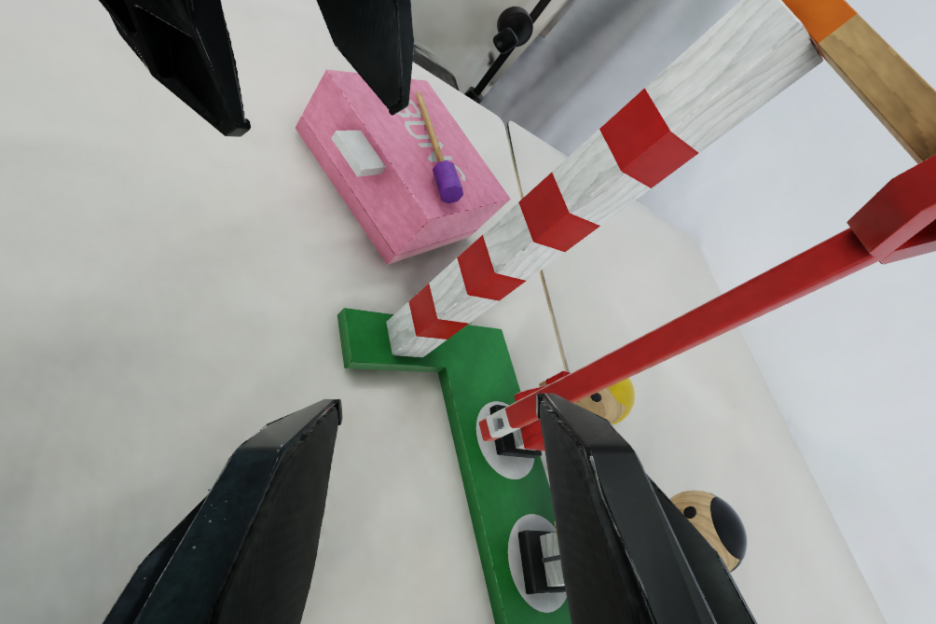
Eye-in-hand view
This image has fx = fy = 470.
To bring the tool in line with the bar at pixel (874, 73), nudge it right.
Compared with the fingertips, the red hanger sits off to the side by 0.096 m right.
To be in line with the point at (422, 94), the fingertips should slide 0.020 m left.
The left/right gap between the gripper fingers and the point at (475, 245) measures 0.012 m right.
The side of the gripper that the point at (150, 257) is on is the left.
The purple tipped stick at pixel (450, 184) is located 0.186 m from the end effector's fingertips.
Along the camera's viewing axis, the red hanger is 0.097 m out.
